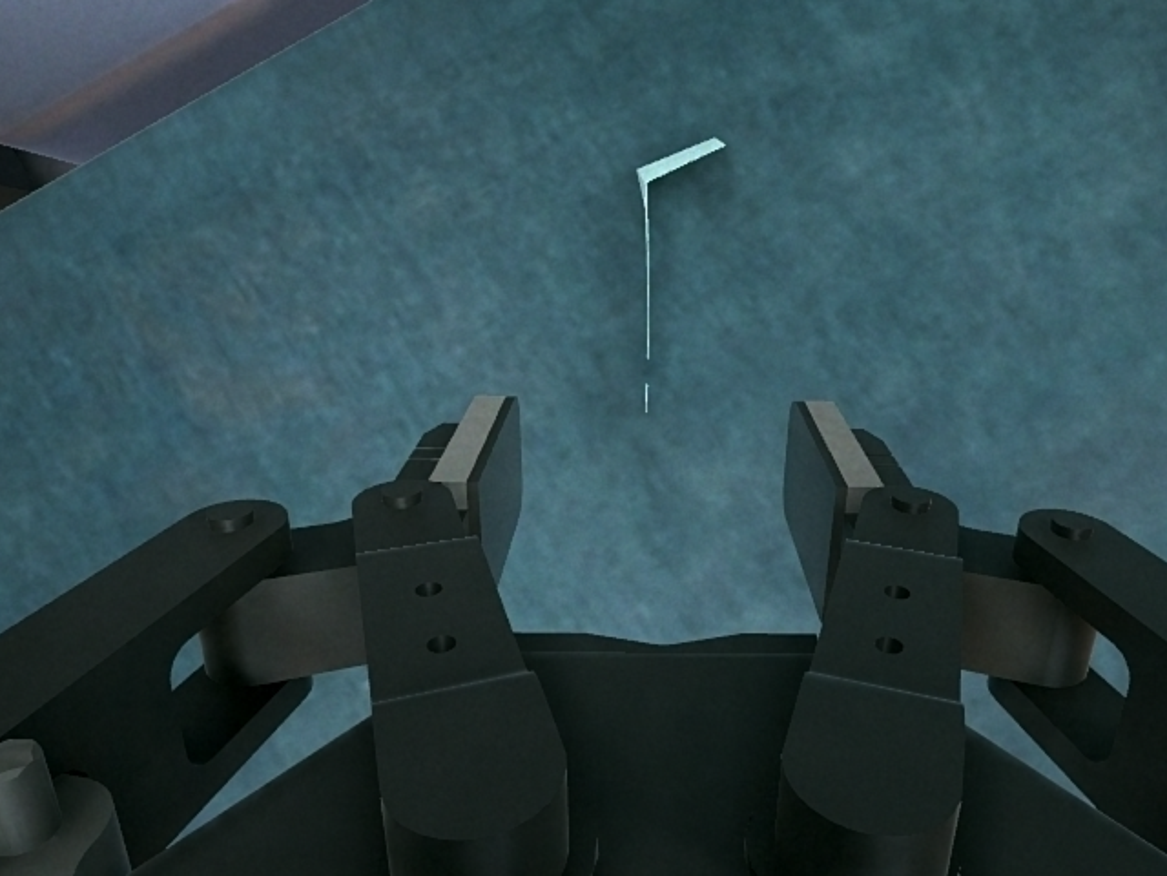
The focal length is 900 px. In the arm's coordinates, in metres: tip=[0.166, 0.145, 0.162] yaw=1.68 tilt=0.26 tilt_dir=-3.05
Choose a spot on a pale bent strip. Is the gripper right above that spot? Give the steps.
Pale bent strip: pixel (704, 146)
Going straight down, the gripper lands at: (647, 408)
Gap right in the image ~ 0.013 m
Gap up in the image ~ 0.066 m
Image right, in the arm's axes = (cos(yaw), sin(yaw)) = (cos(1.68), sin(1.68)) = (-0.109, 0.994)
Image up, in the arm's axes = (-sin(yaw), cos(yaw)) = (-0.994, -0.109)
Move = gap right * image right + gap up * image up = 0.013 * (-0.109, 0.994) + 0.066 * (-0.994, -0.109) = (-0.067, 0.006) m
Target = tip + move = (0.166, 0.145) + (-0.067, 0.006) = (0.099, 0.151) m
Length of the move = sqrt((-0.067)**2 + 0.006**2) = 0.067 m
Lined up (within 0.02 m)? 0.067 >= 0.02, so no
